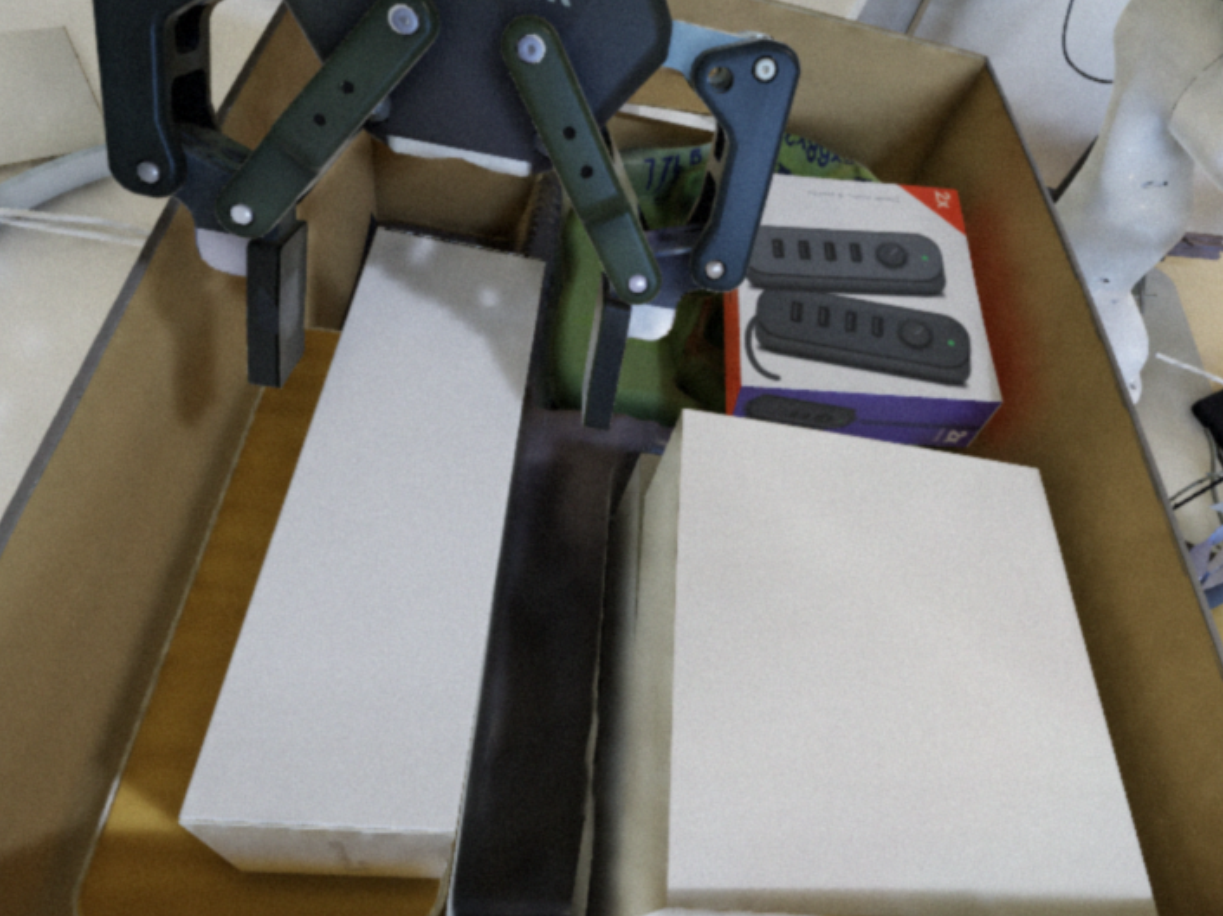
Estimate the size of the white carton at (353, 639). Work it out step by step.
Actual size ≈ 17.7 cm
Endpoints: (307, 874), (434, 237)
Size in pixels = √((434 - 307)² + (874 - 237)²) = 650 px
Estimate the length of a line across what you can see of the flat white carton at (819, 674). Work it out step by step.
Actual size ≈ 14.7 cm
Endpoints: (634, 666), (1096, 686)
Size in pixels = √((1096 - 634)² + (686 - 666)²) = 462 px
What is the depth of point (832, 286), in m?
0.366
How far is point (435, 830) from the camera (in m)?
0.176
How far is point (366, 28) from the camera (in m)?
0.165
